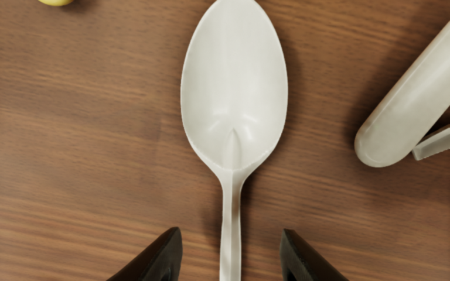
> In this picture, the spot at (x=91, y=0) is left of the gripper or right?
left
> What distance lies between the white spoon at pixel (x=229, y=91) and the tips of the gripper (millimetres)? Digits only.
61
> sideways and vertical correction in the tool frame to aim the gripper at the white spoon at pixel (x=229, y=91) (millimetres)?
left 1 and up 59
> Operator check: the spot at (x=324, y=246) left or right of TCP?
right
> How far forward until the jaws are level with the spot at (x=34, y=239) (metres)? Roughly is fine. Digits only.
0.02
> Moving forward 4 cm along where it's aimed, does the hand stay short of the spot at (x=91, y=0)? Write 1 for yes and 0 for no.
0
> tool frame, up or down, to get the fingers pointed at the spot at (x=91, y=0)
up
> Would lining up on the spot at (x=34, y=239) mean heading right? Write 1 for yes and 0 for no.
0
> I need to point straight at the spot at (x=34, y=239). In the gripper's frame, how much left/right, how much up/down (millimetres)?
left 106 and down 21
